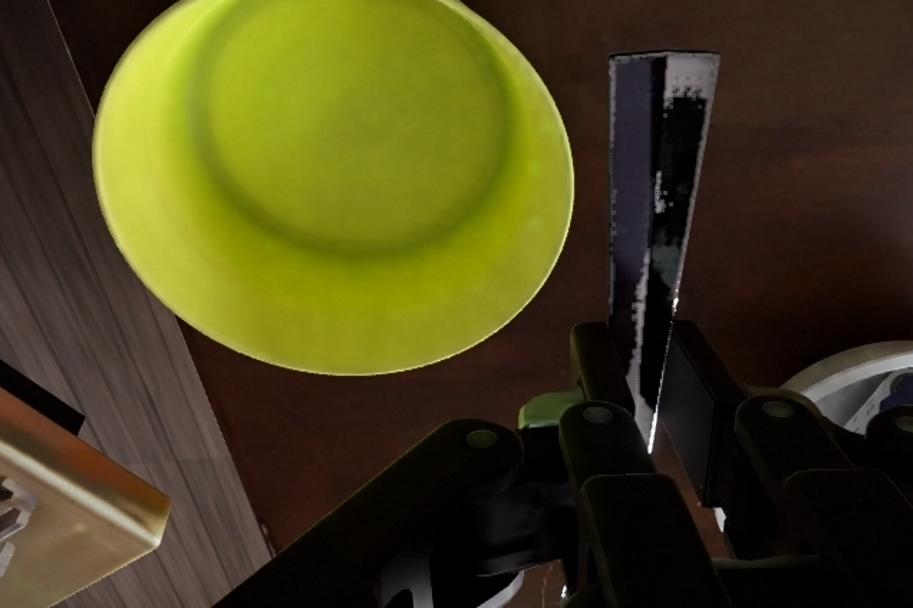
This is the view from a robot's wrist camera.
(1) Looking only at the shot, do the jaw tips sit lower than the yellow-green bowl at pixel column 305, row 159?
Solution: yes
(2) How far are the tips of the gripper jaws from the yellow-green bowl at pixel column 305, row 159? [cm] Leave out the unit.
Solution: 13.0
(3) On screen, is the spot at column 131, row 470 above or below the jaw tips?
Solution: below
